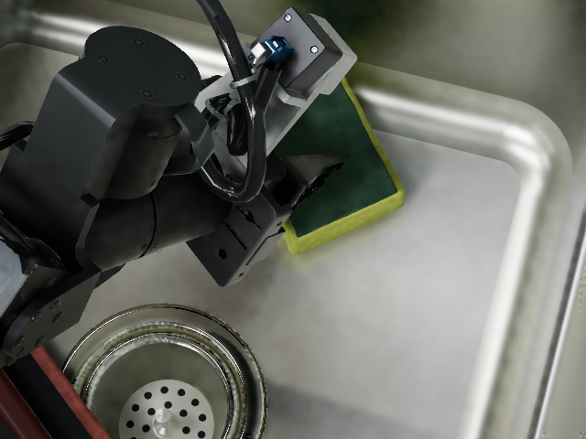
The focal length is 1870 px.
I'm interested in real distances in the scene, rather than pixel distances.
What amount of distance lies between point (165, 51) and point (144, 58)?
1.4cm

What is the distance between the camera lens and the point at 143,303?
1.042m

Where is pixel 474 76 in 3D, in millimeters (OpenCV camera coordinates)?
(100, -79, 1033)

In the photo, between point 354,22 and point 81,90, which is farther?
point 354,22

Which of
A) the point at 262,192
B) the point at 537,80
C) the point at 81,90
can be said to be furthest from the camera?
the point at 537,80

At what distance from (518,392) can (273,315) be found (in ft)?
0.476

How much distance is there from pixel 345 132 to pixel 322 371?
13.5 centimetres

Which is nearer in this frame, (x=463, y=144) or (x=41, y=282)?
(x=41, y=282)

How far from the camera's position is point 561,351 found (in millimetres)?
816

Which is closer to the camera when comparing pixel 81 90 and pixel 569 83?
pixel 81 90

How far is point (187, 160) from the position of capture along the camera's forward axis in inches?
35.02

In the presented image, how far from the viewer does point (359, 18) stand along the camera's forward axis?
101.0 centimetres

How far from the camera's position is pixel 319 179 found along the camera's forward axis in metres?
1.024

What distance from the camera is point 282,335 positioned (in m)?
1.032

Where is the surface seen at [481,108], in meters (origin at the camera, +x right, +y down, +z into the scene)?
(0.107, -0.063, 1.058)

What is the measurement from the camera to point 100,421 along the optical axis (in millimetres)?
1038

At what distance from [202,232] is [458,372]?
0.169 meters

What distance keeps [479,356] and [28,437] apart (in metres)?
0.247

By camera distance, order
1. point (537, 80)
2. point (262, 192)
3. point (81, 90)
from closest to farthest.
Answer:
point (81, 90), point (262, 192), point (537, 80)

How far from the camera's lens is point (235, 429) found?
101.7 centimetres

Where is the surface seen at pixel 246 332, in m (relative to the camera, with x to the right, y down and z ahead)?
(-0.026, 0.063, 1.033)

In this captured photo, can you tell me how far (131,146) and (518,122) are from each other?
0.291 meters

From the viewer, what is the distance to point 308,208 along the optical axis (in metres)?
1.027
